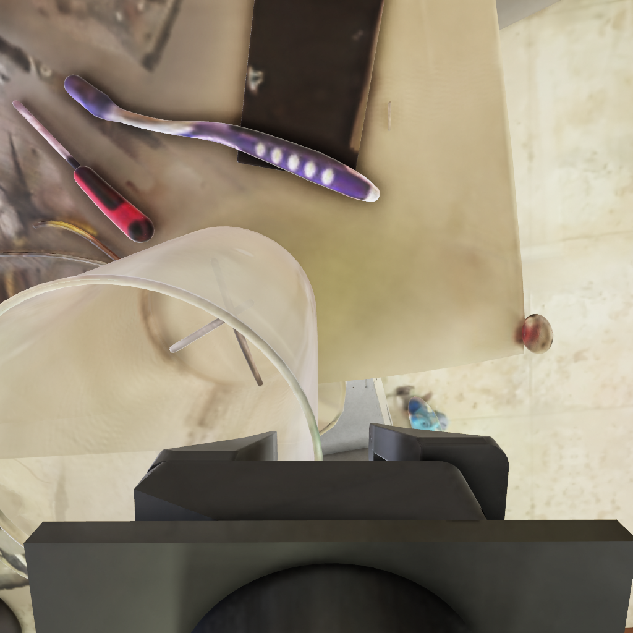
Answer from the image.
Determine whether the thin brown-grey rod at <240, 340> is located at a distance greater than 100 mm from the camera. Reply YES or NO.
YES

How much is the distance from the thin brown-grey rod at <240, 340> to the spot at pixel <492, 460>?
They're about 237 mm apart.

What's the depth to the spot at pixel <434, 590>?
I'd estimate 81 mm.

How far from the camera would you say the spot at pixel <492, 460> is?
Depth: 108 mm.

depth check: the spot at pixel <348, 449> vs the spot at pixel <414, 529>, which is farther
The spot at pixel <348, 449> is deeper.

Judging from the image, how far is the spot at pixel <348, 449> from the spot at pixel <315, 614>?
Best guess: 951 mm.

